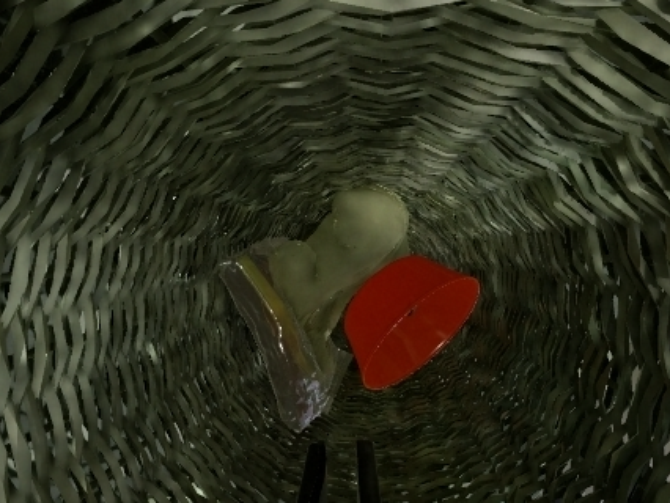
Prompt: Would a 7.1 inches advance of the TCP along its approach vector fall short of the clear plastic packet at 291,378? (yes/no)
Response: No.

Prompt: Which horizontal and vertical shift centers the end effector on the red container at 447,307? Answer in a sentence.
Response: Move 4 inches right and 1 inch up to align with the red container at 447,307.

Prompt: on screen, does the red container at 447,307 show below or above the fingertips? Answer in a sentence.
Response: The red container at 447,307 appears above the fingertips in the 2D image.

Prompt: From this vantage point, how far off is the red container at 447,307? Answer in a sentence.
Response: Its depth is about 11 inches.

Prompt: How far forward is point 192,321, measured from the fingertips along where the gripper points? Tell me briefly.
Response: Roughly 3 inches.

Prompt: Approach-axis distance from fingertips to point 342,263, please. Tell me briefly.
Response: 4 inches forward.

